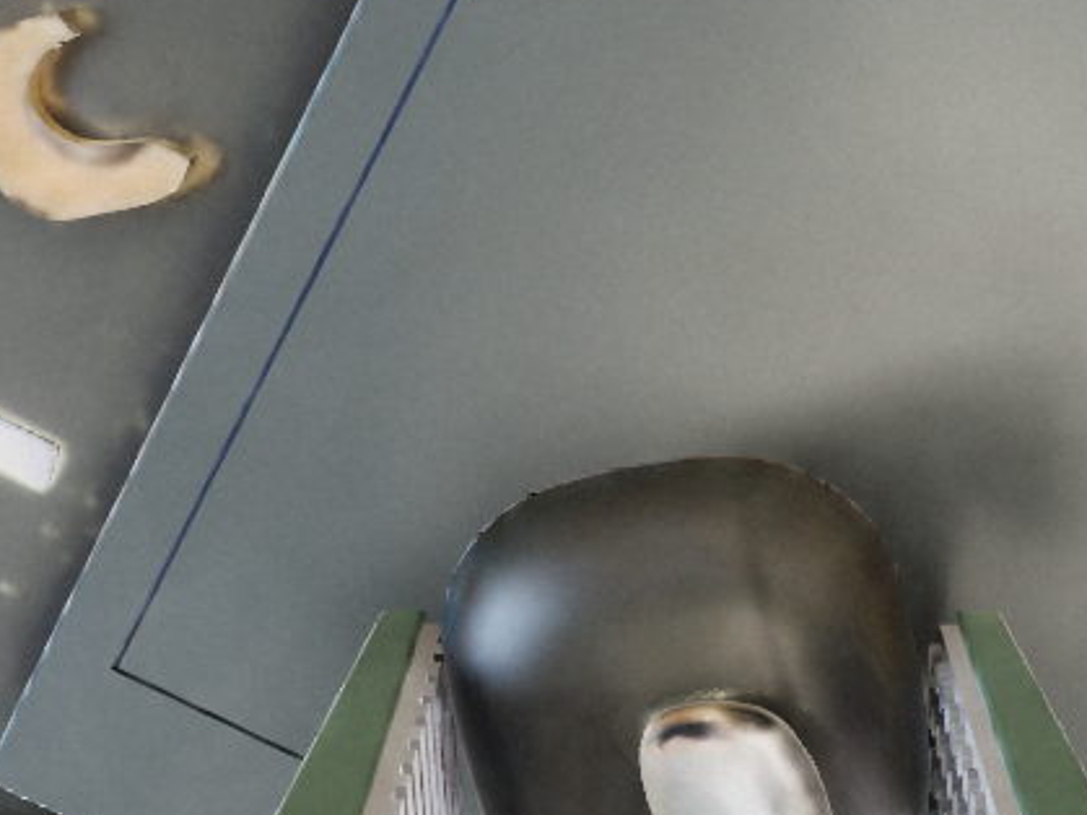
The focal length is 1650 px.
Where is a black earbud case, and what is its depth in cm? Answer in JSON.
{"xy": [699, 754], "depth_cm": 15.9}
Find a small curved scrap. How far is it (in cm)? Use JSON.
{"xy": [6, 112], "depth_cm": 19.4}
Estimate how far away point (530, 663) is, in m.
0.16
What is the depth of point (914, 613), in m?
0.20
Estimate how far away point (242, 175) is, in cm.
20.0
